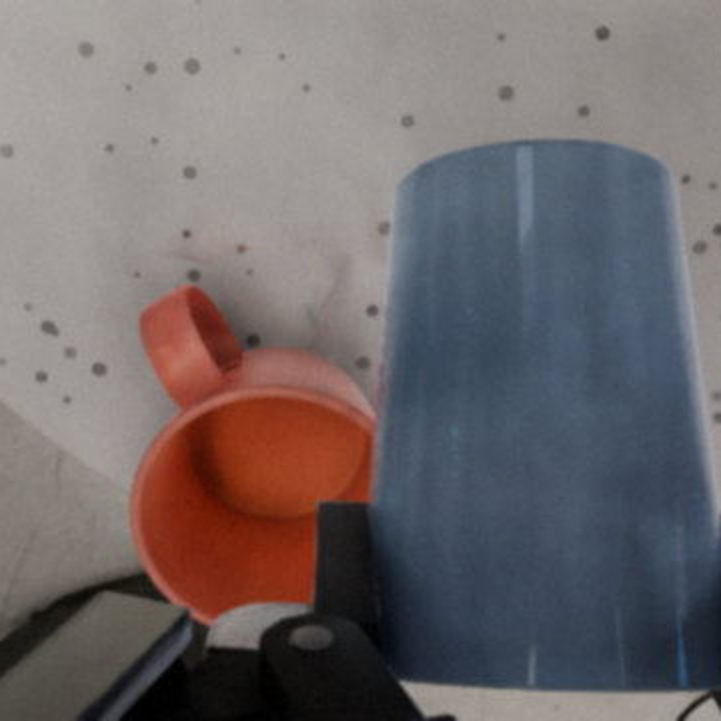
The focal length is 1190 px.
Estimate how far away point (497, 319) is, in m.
0.143
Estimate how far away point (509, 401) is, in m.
0.139
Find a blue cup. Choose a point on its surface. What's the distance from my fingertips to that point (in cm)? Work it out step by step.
Where the fingertips would meet: pixel (526, 556), depth ≈ 16.7 cm
Blue cup: pixel (573, 357), depth ≈ 14.0 cm
Ahead = object depth - fingertip depth = 14.0 - 16.7 = -2.7 cm
Right of the fingertips ≈ 0.0 cm
Down from the fingertips ≈ -2.8 cm
Total distance = √(ahead² + right² + down²) = √((-2.7)² + 0.0² + (-2.8)²) = 3.9 cm
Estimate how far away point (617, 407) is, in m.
0.139
